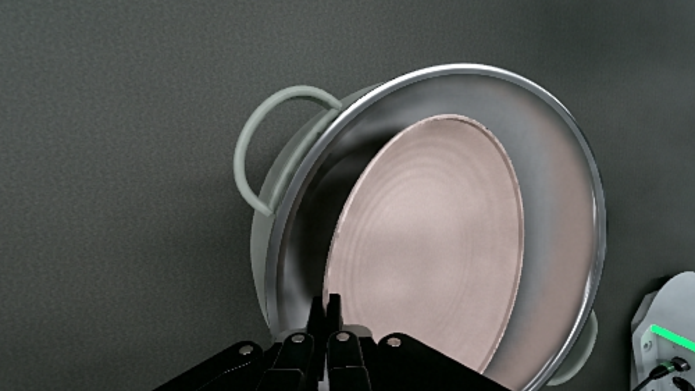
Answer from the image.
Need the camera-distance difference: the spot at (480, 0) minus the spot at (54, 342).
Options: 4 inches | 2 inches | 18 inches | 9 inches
4 inches

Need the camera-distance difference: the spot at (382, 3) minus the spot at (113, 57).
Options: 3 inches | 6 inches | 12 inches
3 inches

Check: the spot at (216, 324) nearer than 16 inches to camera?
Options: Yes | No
Yes

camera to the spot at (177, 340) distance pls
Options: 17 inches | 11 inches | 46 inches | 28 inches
11 inches

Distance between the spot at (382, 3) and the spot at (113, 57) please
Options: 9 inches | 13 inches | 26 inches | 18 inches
9 inches

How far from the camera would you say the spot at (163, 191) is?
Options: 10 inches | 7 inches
10 inches

